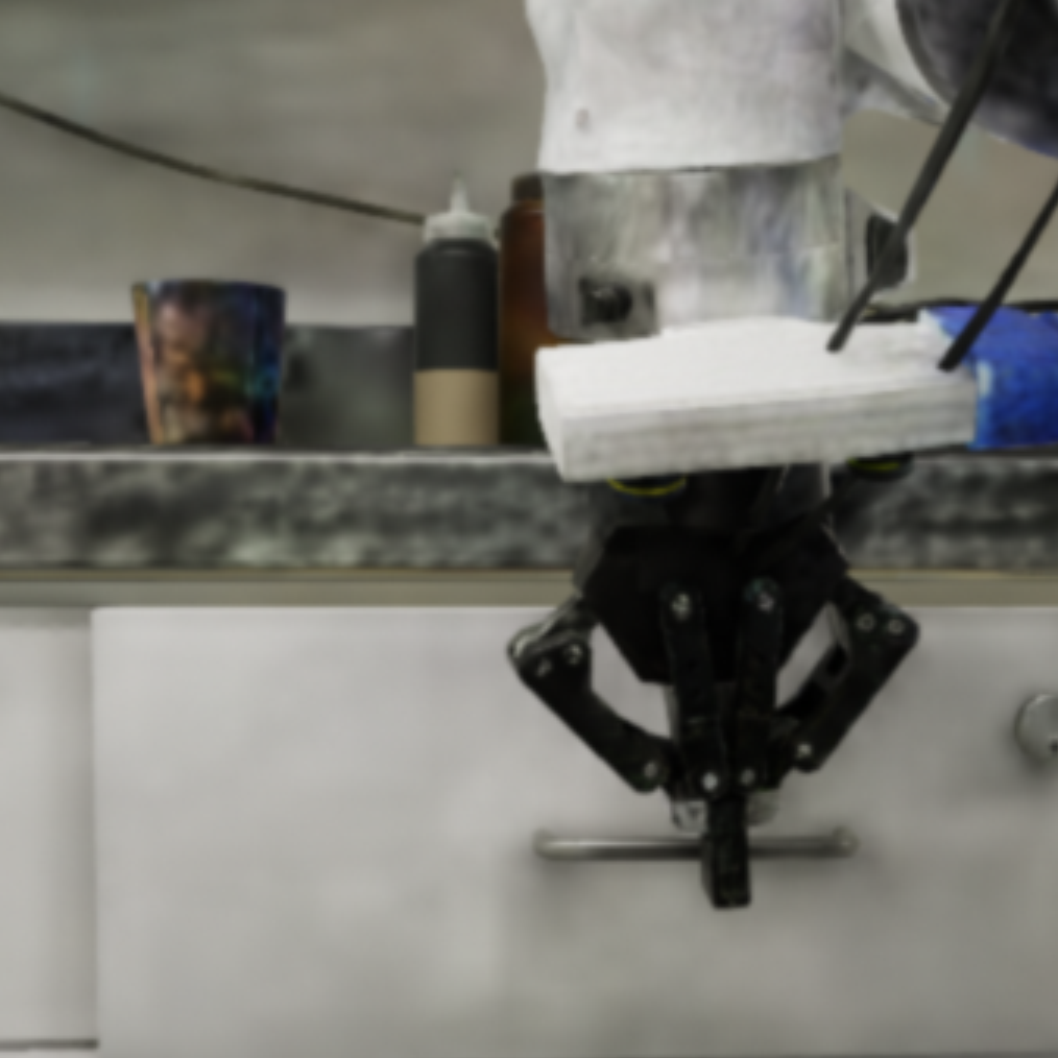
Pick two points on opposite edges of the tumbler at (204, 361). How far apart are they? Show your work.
Actual size ≈ 7.8 cm
Edge pixels: (140, 361), (281, 361)
Size in the image = 281 - 140 = 141 px
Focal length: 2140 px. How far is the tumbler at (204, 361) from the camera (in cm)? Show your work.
Distance from the camera = focal length · actual size / size in the image = 2140 · 7.8 / 141 = 118.4 cm
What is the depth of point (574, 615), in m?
0.64
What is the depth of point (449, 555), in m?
0.74
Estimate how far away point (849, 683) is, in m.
0.66
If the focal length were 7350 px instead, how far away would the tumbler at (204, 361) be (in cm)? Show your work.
Distance from the camera = focal length · actual size / size in the image = 7350 · 7.8 / 141 = 406.6 cm
